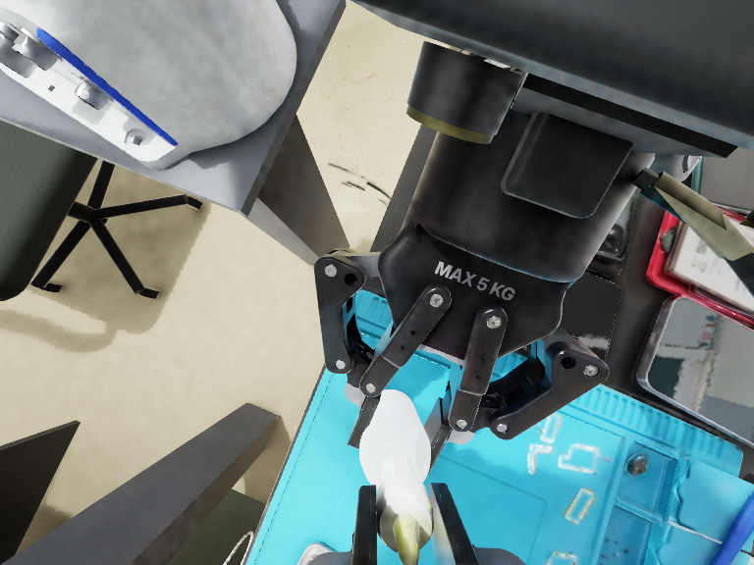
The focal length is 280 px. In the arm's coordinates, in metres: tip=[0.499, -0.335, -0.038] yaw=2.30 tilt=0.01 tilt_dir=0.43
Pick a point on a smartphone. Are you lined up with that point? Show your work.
Smartphone: pixel (673, 363)
Spot straight below the gripper: (397, 468)
Offset right in the picture ~ 0.200 m
Offset up in the picture ~ 0.037 m
Picture right, in the arm's axes = (cos(yaw), sin(yaw)) = (cos(2.30), sin(2.30)) = (-0.666, 0.746)
Picture up, in the arm's axes = (-sin(yaw), cos(yaw)) = (-0.746, -0.666)
Move = offset right * picture right + offset up * picture up = 0.200 * (-0.666, 0.746) + 0.037 * (-0.746, -0.666) = (-0.161, 0.125) m
Target = tip + move = (0.499, -0.335) + (-0.161, 0.125) = (0.338, -0.210) m
Distance to move = sqrt((-0.161)**2 + 0.125**2) = 0.204 m
Lined up (within 0.02 m)? 0.204 >= 0.02, so no
